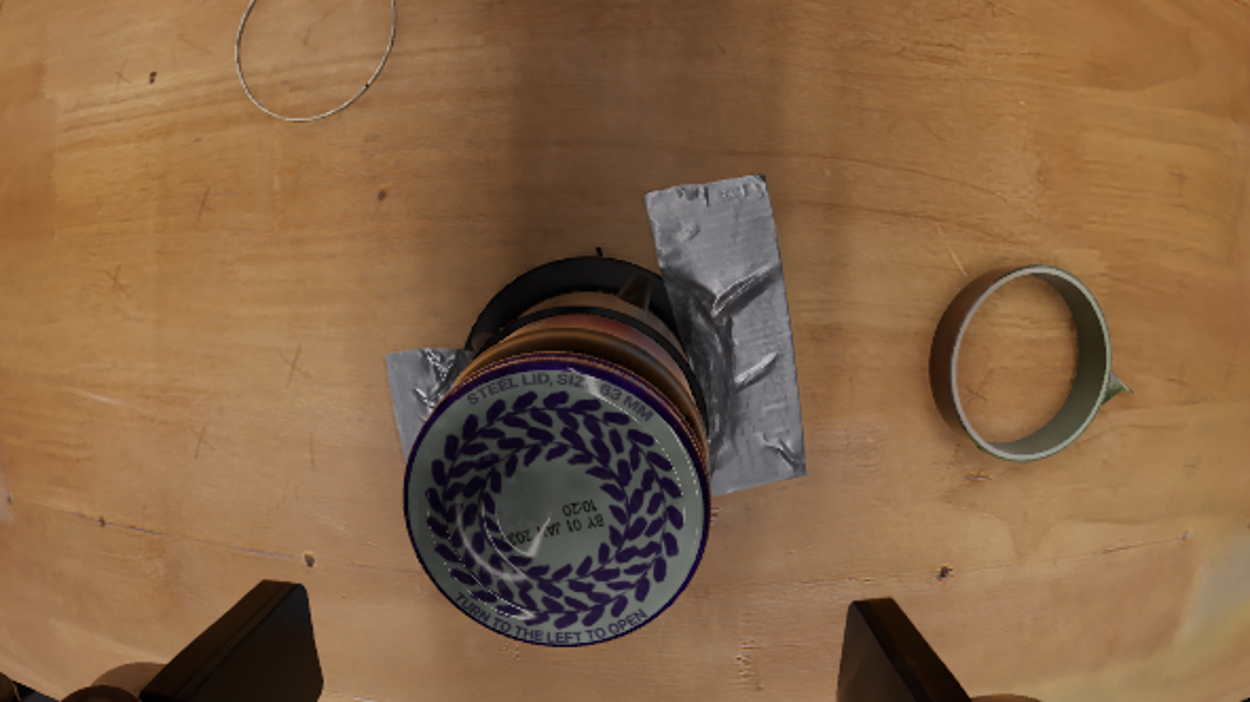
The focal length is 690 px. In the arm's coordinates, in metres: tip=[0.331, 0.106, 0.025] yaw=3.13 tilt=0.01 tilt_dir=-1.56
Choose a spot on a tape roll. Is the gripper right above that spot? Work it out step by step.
Tape roll: pixel (1081, 398)
Spot straight below the gripper: (587, 546)
Offset right in the picture ≈ 0.207 m
Offset up in the picture ≈ 0.001 m
Picture right, in the arm's axes = (cos(yaw), sin(yaw)) = (cos(3.13), sin(3.13)) = (-1.000, 0.012)
Picture up, in the arm's axes = (-sin(yaw), cos(yaw)) = (-0.012, -1.000)
Move = offset right × picture right + offset up × picture up = 0.207 × (-1.000, 0.012) + 0.001 × (-0.012, -1.000) = (-0.207, 0.001) m
Goal = tip + move = (0.331, 0.106) + (-0.207, 0.001) = (0.124, 0.107) m
Length of the move = √((-0.207)² + 0.001²) = 0.207 m
Lined up (within 0.02 m)? 0.207 ≥ 0.02, so no
